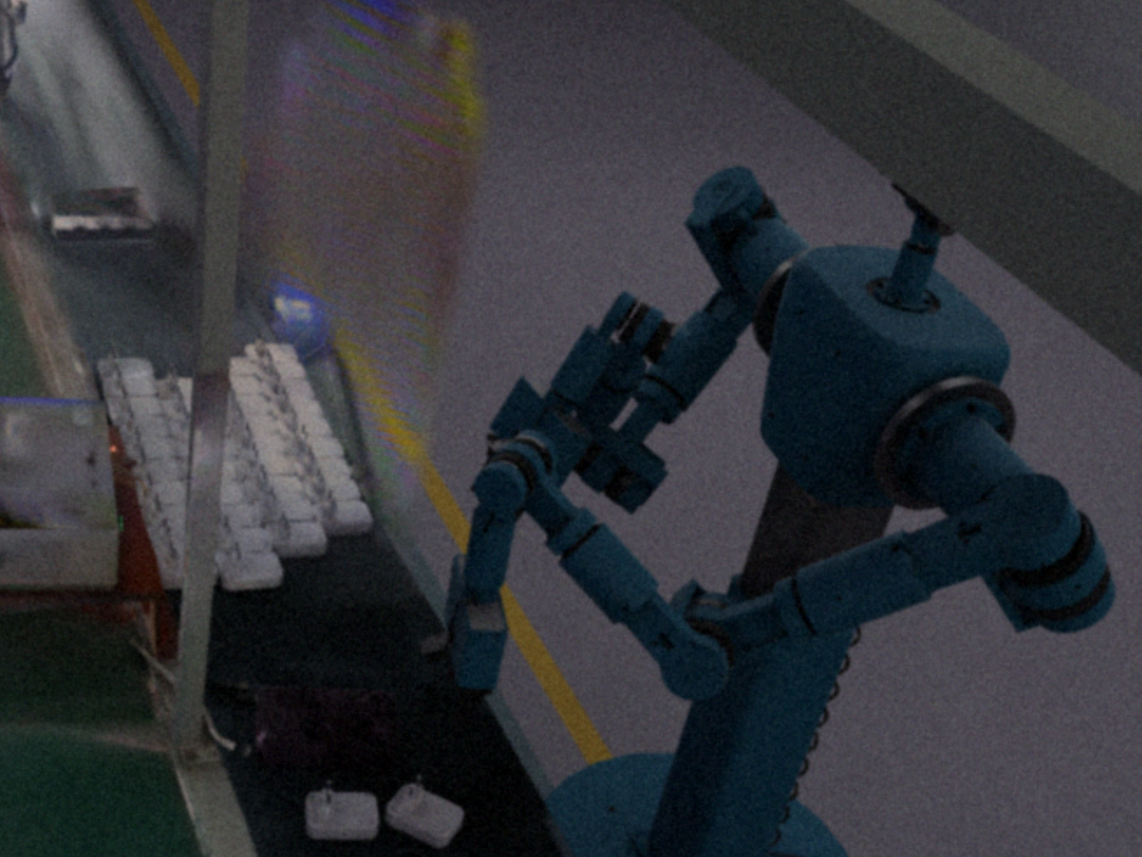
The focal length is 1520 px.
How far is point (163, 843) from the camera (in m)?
1.762
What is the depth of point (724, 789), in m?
2.257
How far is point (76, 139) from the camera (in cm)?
322.2
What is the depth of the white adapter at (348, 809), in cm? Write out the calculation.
Physical size ≈ 8.7 cm
Edges: (304, 809), (377, 809)
Size in the image = 377 - 304 = 73 px
Depth = focal length × physical size / size in the image = 1520 × 8.7 / 73 = 181.2 cm
